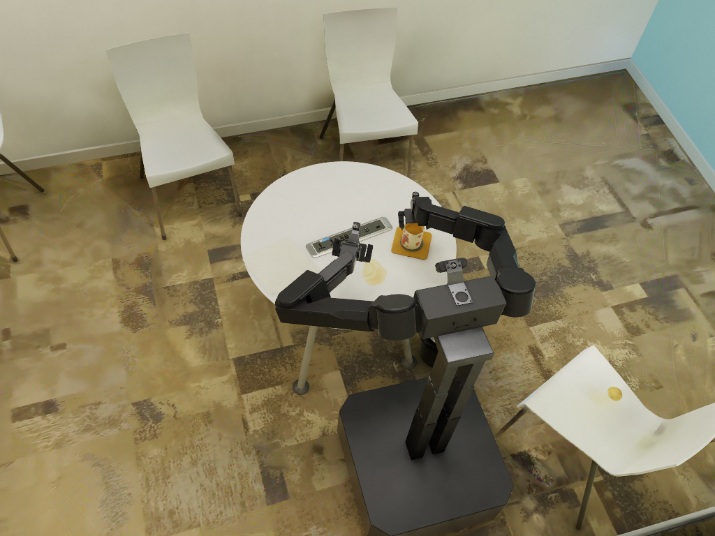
Along the optical axis, what's the offset from the spot at column 303, row 283 to the spot at column 368, row 98? [m]
Depth difference is 1.59 m.
If I'm looking through this camera, how far away is the white chair located at column 623, row 428? [m]
It's roughly 2.59 m from the lens.
the depth at the cream rectangular sheet located at column 263, row 259? [m]
That's 2.59 m.
How much distance separates the camera from the spot at column 140, row 419? [m]
Roughly 2.91 m.
Depth reading at the spot at column 510, row 173? [m]
4.03 m or so.
What is the depth value of the spot at column 558, row 453? [m]
Somewhere near 2.96 m.
